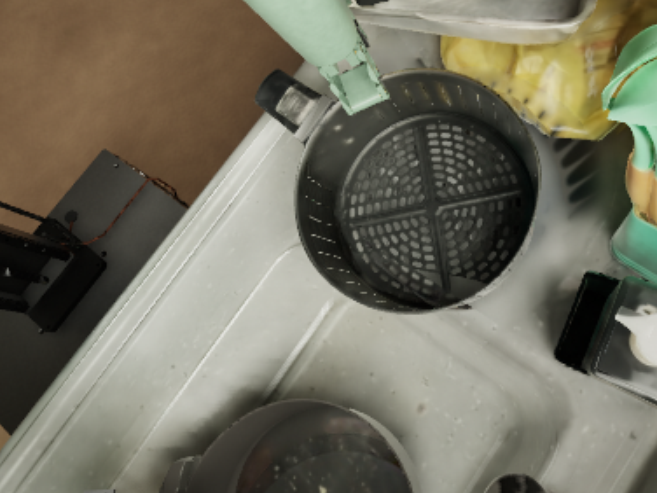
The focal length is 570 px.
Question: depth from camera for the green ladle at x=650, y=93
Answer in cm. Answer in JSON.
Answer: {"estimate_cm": 24.6}

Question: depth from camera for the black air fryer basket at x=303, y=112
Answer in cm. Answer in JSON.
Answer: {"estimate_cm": 51.6}

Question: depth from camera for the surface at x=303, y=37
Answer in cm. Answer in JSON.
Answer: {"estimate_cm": 32.8}

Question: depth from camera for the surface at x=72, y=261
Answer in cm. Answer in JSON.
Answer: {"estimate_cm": 121.8}

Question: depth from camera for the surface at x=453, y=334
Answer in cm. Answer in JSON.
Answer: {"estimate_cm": 57.5}

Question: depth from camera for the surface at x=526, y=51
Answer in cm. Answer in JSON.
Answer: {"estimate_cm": 49.3}

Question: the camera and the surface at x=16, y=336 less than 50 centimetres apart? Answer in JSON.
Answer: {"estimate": false}

